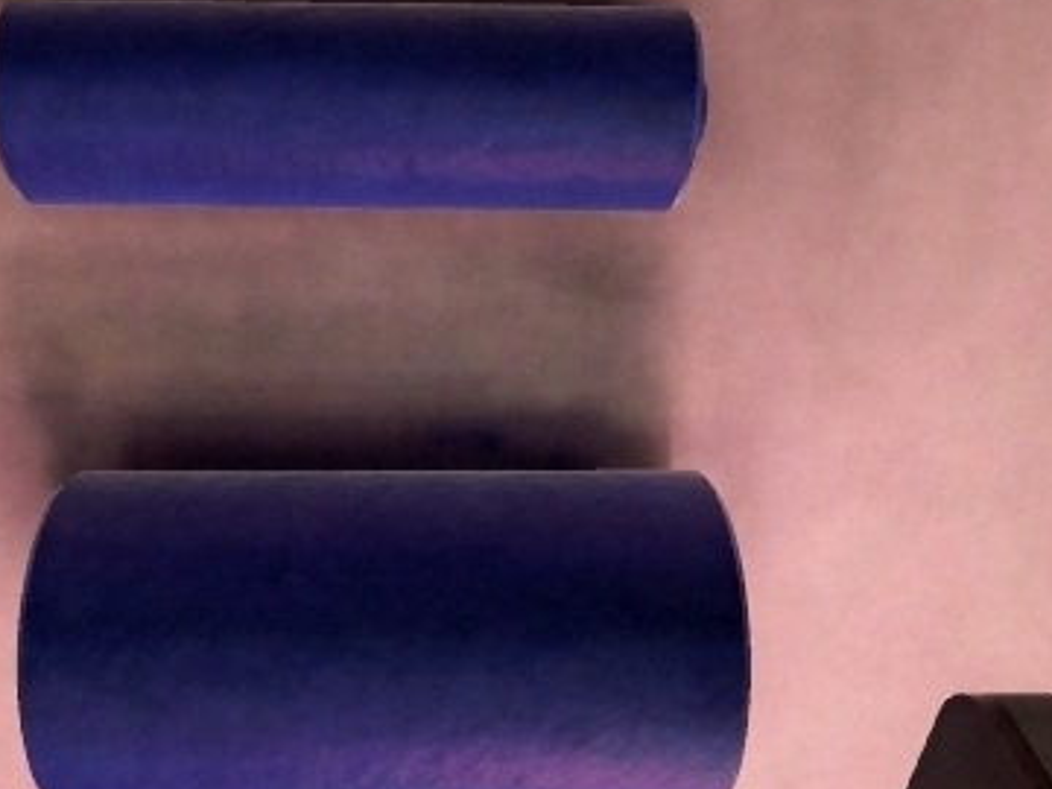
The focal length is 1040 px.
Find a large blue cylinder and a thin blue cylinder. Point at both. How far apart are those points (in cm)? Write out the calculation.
Large blue cylinder: pixel (220, 670), depth: about 8.1 cm
Thin blue cylinder: pixel (571, 80), depth: about 7.0 cm
Gap in the image plane: about 4.9 cm
Depth gap = 8.1 - 7.0 = 1.1 cm
Total distance = sqrt(gap in the image plane^2 + depth gap^2) = sqrt(4.9^2 + 1.1^2) = 5.0 cm
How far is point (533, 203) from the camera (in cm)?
7.7
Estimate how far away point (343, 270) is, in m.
0.09
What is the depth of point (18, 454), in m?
0.10
